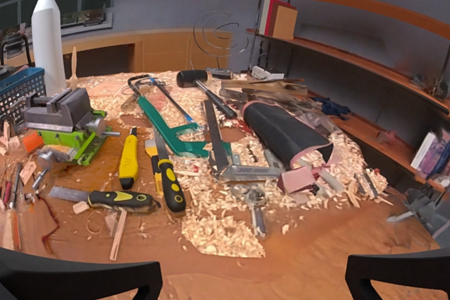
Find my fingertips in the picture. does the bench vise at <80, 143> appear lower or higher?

higher

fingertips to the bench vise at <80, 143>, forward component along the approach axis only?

21.3 cm

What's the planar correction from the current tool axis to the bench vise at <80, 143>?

30.7 cm to the left / 7.0 cm up

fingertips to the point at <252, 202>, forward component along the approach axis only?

24.1 cm

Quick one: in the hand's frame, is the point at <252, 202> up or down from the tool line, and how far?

1.6 cm down

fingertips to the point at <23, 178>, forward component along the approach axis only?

13.9 cm

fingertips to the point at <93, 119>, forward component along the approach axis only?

26.0 cm

